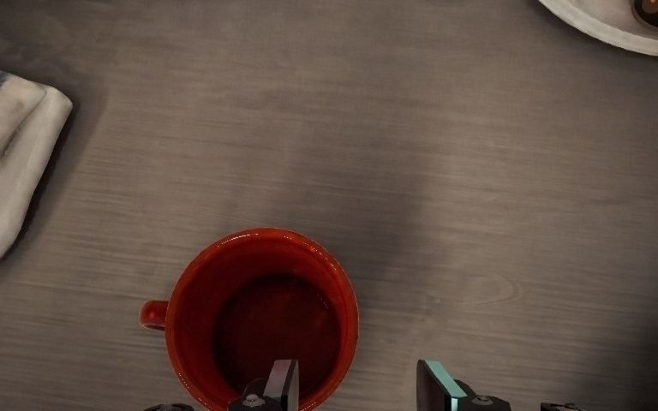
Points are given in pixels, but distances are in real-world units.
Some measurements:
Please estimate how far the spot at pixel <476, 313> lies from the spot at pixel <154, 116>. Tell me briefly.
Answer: My estimate is 26.4 centimetres.
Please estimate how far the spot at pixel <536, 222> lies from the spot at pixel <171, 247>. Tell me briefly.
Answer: My estimate is 24.6 centimetres.
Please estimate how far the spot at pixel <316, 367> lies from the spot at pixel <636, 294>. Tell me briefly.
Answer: My estimate is 21.0 centimetres.
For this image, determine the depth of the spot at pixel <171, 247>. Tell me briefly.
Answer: Looks like 32.0 centimetres.
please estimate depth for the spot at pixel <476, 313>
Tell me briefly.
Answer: Somewhere near 30.6 centimetres.
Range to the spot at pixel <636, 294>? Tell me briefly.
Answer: The camera is 31.1 centimetres from the spot at pixel <636, 294>.
